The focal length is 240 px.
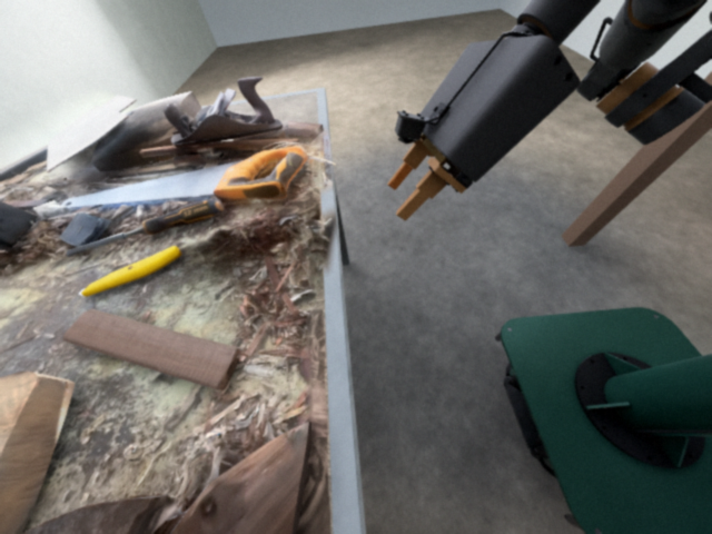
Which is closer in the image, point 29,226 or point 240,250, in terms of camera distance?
point 240,250

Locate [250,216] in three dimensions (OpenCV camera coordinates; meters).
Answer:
(-0.197, -0.095, 0.449)

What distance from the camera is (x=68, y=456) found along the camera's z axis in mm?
256

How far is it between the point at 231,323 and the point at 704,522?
3.278ft

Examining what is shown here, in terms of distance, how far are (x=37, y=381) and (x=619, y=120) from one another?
0.842 m

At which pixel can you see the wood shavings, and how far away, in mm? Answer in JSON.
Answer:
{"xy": [267, 421], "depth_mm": 251}

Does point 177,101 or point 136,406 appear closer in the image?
point 136,406

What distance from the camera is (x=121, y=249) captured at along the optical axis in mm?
428

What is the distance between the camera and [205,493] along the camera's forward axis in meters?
0.211

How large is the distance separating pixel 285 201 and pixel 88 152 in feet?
2.136

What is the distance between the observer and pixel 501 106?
0.175 m

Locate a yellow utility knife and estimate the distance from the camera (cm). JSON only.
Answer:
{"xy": [170, 255], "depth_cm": 39.1}

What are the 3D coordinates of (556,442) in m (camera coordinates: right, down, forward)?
(0.485, 0.424, 0.580)

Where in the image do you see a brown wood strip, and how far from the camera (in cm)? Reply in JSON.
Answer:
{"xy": [164, 350], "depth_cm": 29.7}

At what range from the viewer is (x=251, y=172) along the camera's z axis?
48.3 cm

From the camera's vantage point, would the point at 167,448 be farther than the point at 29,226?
No

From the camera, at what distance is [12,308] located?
0.377 meters

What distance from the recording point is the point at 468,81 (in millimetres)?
216

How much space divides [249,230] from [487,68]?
15.18 inches

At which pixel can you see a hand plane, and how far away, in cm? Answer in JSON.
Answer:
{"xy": [224, 122], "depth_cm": 52.3}

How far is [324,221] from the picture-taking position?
1.374 feet

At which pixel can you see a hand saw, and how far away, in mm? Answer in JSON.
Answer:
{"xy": [226, 175], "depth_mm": 471}
